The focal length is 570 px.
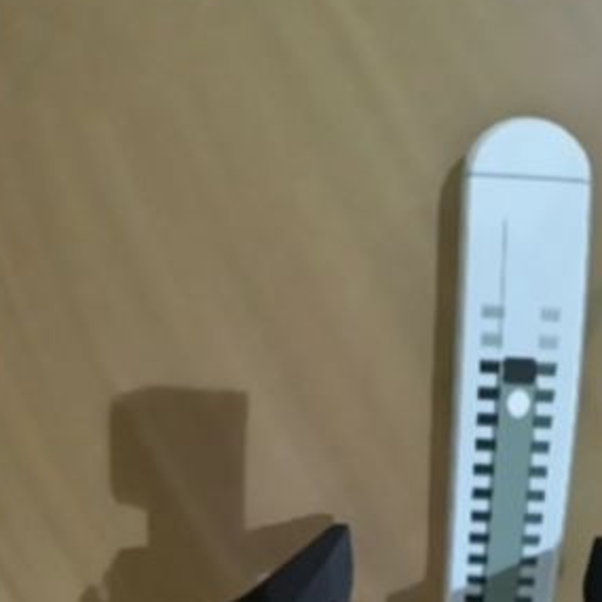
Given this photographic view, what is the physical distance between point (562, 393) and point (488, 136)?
4.7 centimetres

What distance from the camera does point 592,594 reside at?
0.08m

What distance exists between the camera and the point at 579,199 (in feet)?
0.28

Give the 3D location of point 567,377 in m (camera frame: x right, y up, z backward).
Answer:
(0.045, -0.013, -0.089)

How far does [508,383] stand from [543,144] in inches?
1.66

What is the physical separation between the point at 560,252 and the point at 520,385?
0.02 m

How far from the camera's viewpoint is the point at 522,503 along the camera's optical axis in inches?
3.66

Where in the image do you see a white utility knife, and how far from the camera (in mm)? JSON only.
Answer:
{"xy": [514, 336], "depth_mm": 91}

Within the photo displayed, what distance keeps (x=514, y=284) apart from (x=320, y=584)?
0.193ft

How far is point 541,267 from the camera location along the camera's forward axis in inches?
3.51

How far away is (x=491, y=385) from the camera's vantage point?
0.09 m

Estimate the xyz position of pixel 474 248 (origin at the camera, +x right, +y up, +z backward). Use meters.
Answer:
(0.029, 0.009, -0.092)

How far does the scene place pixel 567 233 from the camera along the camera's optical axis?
0.286 feet

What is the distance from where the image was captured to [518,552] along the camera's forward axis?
3.70 inches

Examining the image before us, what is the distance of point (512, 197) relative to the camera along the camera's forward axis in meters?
0.09
